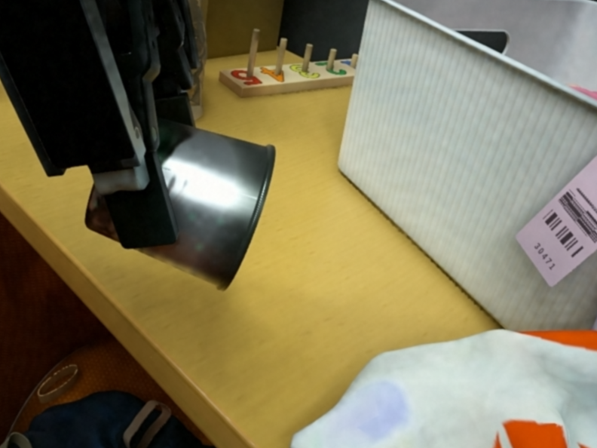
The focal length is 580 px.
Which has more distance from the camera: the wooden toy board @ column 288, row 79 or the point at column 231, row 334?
wooden toy board @ column 288, row 79

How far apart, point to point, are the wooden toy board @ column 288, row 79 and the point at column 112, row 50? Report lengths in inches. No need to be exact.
19

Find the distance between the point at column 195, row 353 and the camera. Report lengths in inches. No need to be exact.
13

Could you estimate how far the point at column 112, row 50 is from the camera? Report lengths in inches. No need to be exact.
8

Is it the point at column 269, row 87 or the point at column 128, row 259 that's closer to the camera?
point at column 128, row 259

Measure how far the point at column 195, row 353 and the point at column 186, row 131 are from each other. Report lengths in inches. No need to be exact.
6

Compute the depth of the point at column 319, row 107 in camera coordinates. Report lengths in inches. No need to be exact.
25

